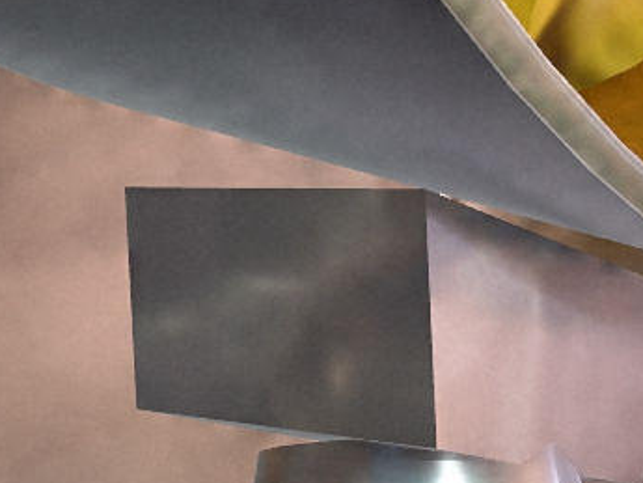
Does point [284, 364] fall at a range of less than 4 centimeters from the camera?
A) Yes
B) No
B
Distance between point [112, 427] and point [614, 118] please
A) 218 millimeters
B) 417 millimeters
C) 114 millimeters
C
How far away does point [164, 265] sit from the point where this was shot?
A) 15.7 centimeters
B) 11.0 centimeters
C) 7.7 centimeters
B
